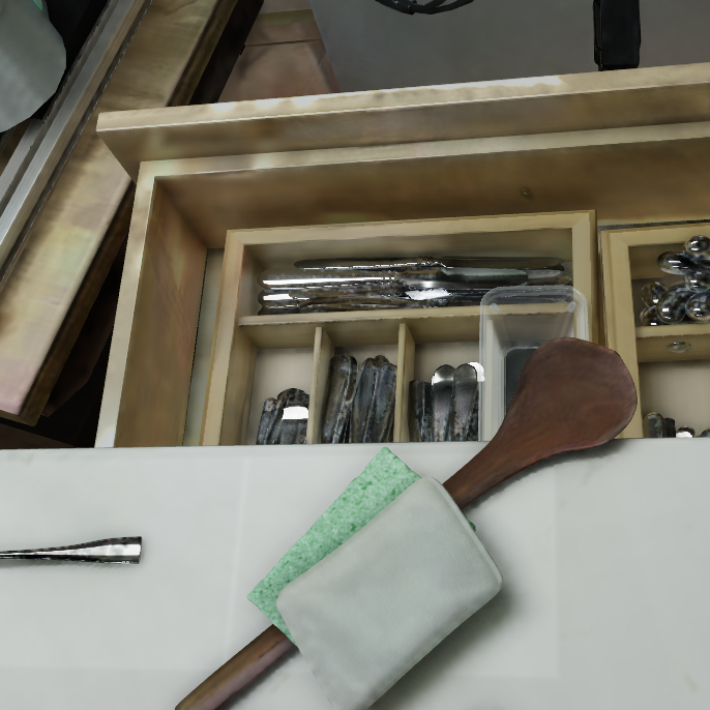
Between the brown wooden cooking spoon at 561,393 and the metal cutlery at 699,243, the distance is 22.8 centimetres.
The depth of the surface at 130,15 minus the depth of the metal cutlery at 699,243 comes out to 30.6 centimetres.
Of the brown wooden cooking spoon at 561,393 and the surface at 652,160, the one with the larger depth is the surface at 652,160.
The depth of the white sponge at 348,634 is 47.0 centimetres.
